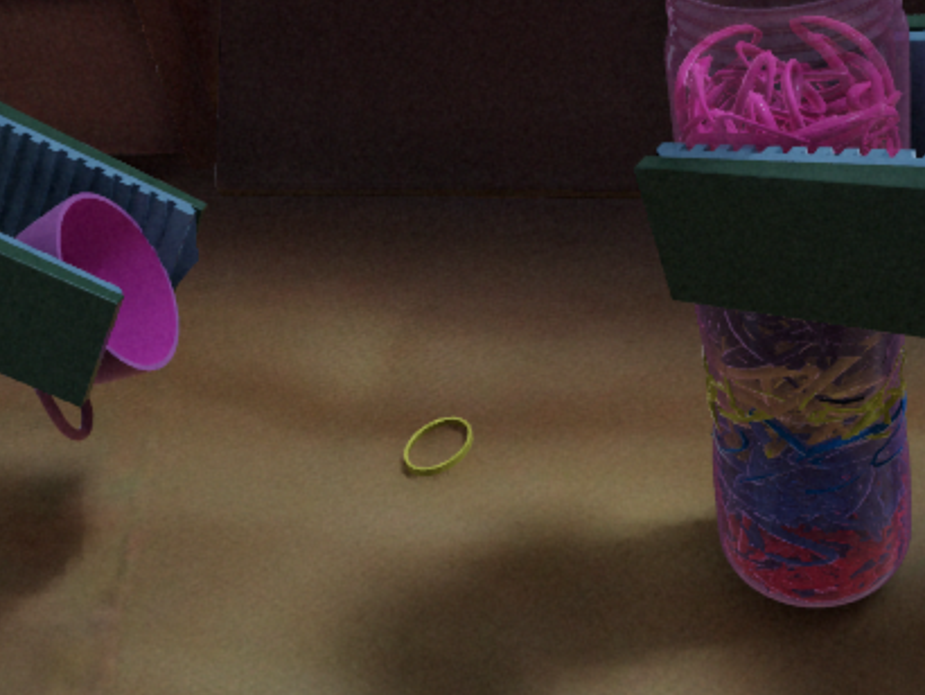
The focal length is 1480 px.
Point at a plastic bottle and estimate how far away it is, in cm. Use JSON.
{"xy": [752, 55], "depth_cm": 20.4}
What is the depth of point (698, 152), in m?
0.216
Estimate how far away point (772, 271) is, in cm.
21.2
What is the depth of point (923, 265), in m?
0.194
